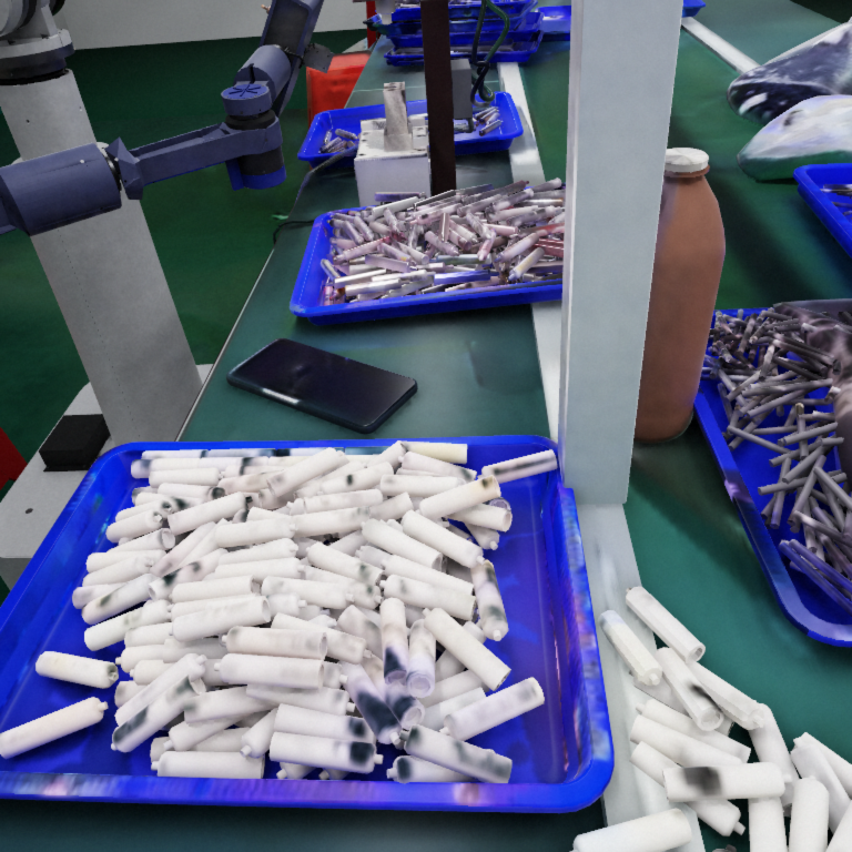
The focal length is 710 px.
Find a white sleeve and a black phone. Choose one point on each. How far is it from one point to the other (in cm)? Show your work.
White sleeve: pixel (206, 626), depth ≈ 37.1 cm
Black phone: pixel (283, 375), depth ≈ 64.1 cm
Offset across the image ≈ 15.0 cm
Depth offset = 64.1 - 37.1 = 27.0 cm
Distance = sqrt(offset across the image^2 + depth offset^2) = sqrt(15.0^2 + 27.0^2) = 30.9 cm
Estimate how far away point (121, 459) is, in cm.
53.8
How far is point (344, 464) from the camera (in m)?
0.502
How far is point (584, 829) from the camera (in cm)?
33.3
